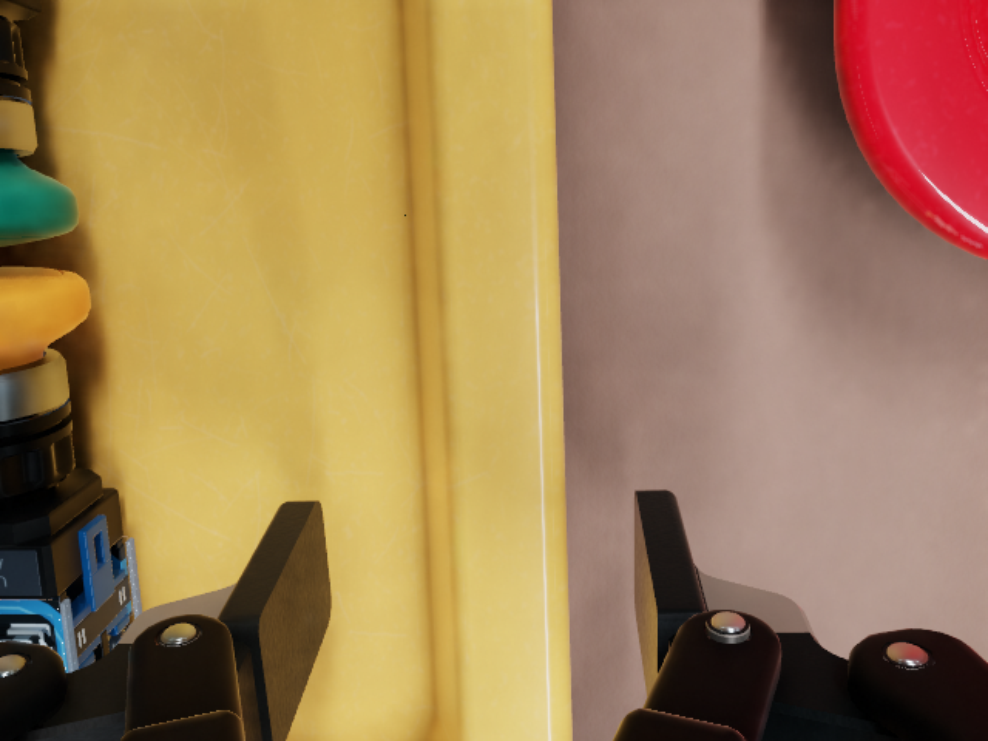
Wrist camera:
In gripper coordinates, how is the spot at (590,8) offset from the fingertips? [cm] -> 1.7 centimeters to the right; 8.3 centimeters up; 3.8 centimeters forward
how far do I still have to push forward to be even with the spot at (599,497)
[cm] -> 2.4 centimeters
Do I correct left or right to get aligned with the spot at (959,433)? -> Right
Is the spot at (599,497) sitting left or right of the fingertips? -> Right
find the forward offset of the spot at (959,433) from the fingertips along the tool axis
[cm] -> 2.5 centimeters
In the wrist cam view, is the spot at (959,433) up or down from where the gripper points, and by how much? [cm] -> 1.1 centimeters up
